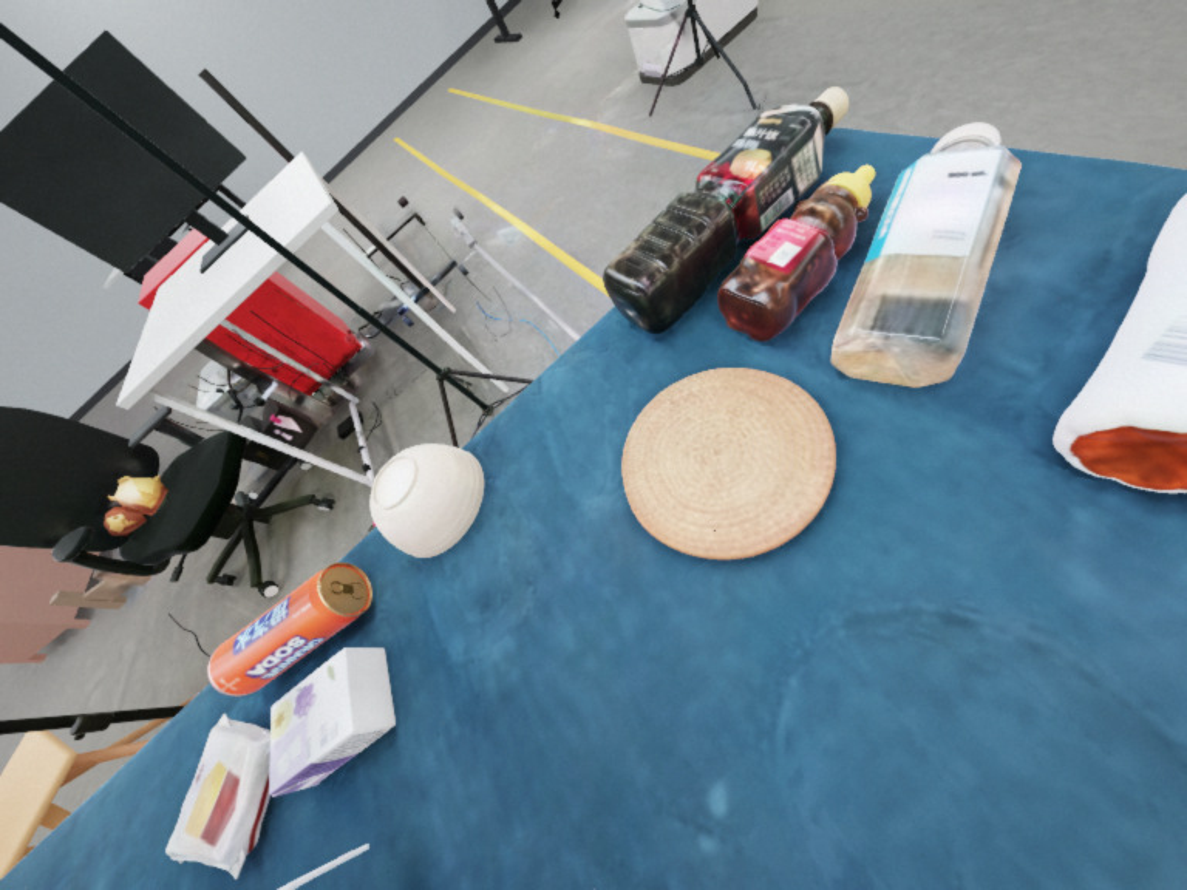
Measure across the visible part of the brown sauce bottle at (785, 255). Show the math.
True size ~ 6.1 cm
Edge pixels: (764, 236), (822, 289)
Apparent size = sqrt((822 - 764)**2 + (289 - 236)**2) = 79 px
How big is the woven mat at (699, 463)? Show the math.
True size ~ 15.1 cm
Edge pixels: (621, 463), (836, 463)
Apparent size = 836 - 621 = 215 px
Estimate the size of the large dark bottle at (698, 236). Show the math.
True size ~ 26.8 cm
Edge pixels: (621, 313), (829, 107)
Apparent size = sqrt((829 - 621)**2 + (313 - 107)**2) = 293 px
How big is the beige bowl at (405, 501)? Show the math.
True size ~ 10.0 cm
Edge pixels: (391, 459), (465, 532)
Apparent size = sqrt((465 - 391)**2 + (532 - 459)**2) = 104 px
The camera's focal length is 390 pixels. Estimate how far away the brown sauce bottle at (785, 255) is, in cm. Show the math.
Distance = focal length * true size / apparent size = 390 * 6.1 / 79 = 30.1 cm
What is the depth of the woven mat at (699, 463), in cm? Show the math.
Distance = focal length * true size / apparent size = 390 * 15.1 / 215 = 27.4 cm
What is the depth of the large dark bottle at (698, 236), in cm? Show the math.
Distance = focal length * true size / apparent size = 390 * 26.8 / 293 = 35.7 cm
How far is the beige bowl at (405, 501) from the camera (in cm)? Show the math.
Distance = focal length * true size / apparent size = 390 * 10.0 / 104 = 37.5 cm
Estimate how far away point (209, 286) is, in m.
1.17
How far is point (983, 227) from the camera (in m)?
0.24
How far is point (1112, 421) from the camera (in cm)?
17.7
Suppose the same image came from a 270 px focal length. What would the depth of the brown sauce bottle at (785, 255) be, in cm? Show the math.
Distance = focal length * true size / apparent size = 270 * 6.1 / 79 = 20.8 cm
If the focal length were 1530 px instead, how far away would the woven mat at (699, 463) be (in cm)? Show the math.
Distance = focal length * true size / apparent size = 1530 * 15.1 / 215 = 107.5 cm
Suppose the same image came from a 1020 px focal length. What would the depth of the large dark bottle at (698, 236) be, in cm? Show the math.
Distance = focal length * true size / apparent size = 1020 * 26.8 / 293 = 93.3 cm
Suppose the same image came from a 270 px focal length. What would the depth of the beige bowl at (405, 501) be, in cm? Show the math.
Distance = focal length * true size / apparent size = 270 * 10.0 / 104 = 26.0 cm
